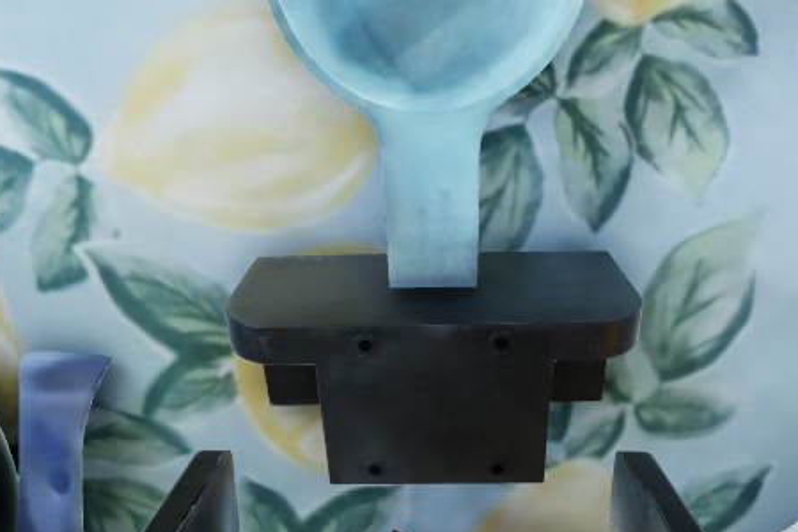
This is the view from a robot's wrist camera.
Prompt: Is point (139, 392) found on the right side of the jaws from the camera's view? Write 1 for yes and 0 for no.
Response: 0

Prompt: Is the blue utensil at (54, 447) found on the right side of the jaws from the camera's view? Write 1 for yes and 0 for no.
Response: 0

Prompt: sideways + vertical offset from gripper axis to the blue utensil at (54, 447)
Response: 4.2 inches left; 0.6 inches down

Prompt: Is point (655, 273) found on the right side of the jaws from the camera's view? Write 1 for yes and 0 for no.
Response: 1

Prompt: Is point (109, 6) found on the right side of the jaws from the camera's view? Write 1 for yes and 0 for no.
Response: 0

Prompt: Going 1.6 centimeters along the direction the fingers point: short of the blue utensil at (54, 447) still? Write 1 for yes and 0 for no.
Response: 1

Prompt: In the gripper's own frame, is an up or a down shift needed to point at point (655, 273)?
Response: up

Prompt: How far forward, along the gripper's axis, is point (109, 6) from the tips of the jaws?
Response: 2.1 inches

